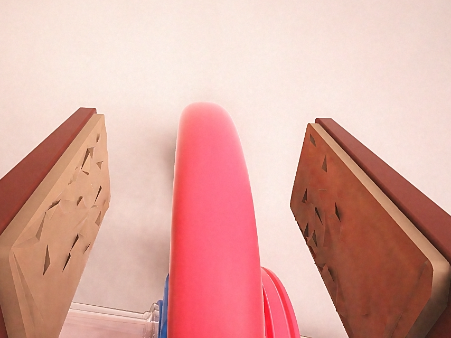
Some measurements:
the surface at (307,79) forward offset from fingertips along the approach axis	5.6 centimetres
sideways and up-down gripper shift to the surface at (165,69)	1.4 centimetres to the left, 0.5 centimetres up
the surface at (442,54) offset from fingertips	8.4 centimetres to the right, 1.5 centimetres up, 4.8 centimetres forward
